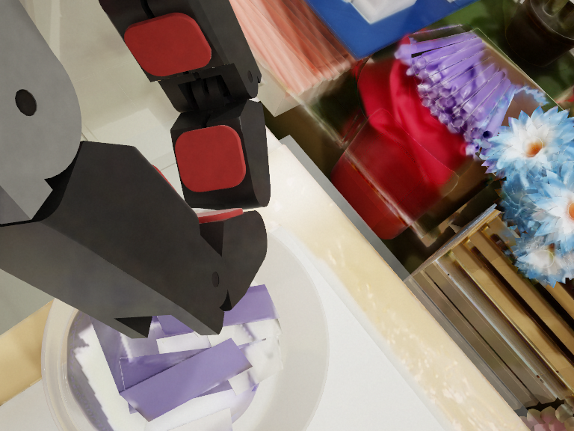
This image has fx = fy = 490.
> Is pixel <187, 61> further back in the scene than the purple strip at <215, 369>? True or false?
False.
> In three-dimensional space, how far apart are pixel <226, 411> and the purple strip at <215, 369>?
It's about 2.2 cm.
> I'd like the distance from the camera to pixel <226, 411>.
The camera is 25.8 cm from pixel <226, 411>.
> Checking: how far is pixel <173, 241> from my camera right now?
Somewhere near 16.1 cm.
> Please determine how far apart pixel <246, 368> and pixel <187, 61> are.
I get 15.9 cm.
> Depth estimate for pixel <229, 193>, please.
The depth is 24.0 cm.
